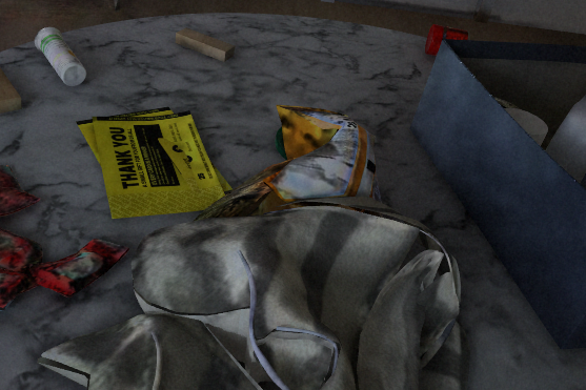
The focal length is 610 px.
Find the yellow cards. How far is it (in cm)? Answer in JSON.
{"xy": [139, 192], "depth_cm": 54.7}
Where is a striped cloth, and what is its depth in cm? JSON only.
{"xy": [342, 255], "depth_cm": 45.4}
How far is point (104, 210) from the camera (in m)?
0.525
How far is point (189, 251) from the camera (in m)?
0.426
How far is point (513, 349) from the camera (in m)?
0.466
